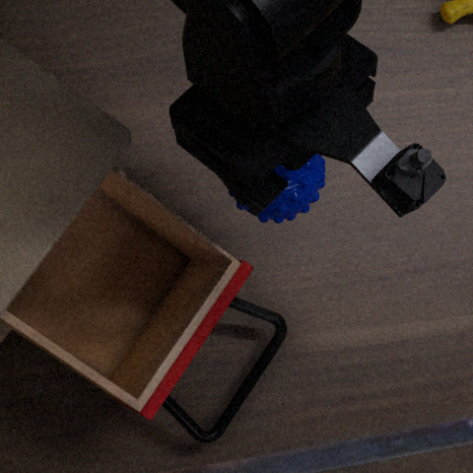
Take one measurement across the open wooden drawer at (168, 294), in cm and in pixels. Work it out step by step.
Physical size ≈ 11.4 cm
Endpoints: (101, 389), (209, 239)
Size in pixels = √((209 − 101)² + (389 − 239)²) = 185 px
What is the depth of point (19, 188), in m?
0.619
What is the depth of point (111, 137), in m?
0.635
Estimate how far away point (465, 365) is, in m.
0.791
